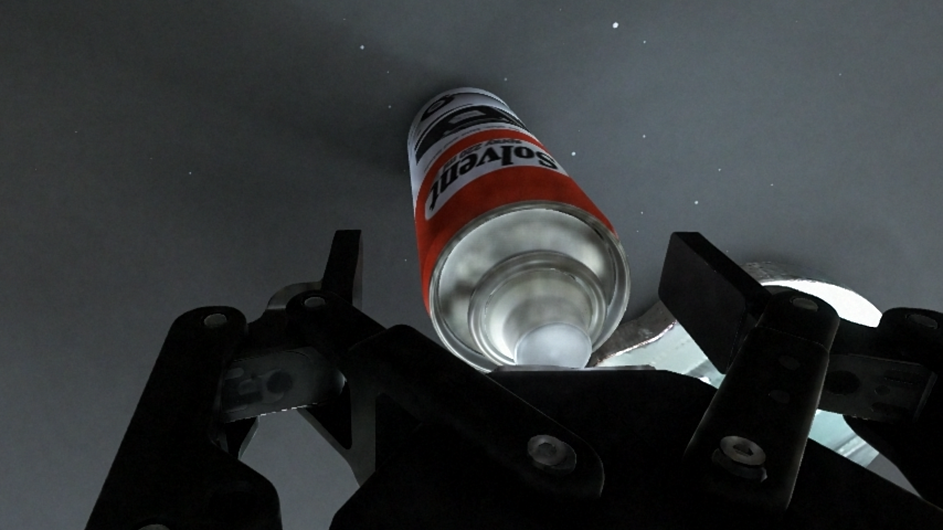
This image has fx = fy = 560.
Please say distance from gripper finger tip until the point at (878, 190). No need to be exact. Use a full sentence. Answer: The gap from the gripper tips to the point at (878, 190) is around 9 inches.
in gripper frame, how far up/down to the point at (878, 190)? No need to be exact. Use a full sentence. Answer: The up/down offset of the point at (878, 190) from the tool axis, in the end effector's frame, is 1 inch down.
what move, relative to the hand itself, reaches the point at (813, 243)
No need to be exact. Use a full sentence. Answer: The move that takes the tool tip to the point at (813, 243), in its own frame, is 7 inches right, 2 inches down and 4 inches forward.
